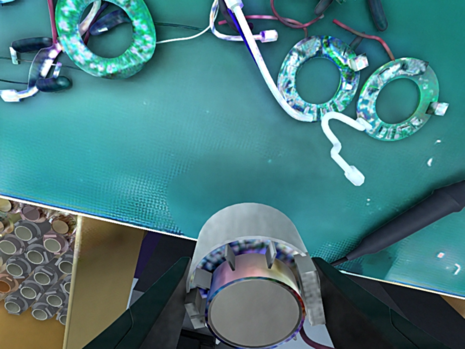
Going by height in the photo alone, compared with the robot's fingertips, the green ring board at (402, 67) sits higher.
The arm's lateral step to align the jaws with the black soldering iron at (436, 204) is 15.5 cm right.
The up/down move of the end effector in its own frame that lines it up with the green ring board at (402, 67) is 9.8 cm up.
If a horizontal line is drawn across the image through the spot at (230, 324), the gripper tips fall above it.
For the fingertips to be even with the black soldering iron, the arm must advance 7.2 cm.
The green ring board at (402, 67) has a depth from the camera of 15.4 cm.
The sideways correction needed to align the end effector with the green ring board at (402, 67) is 11.3 cm right.
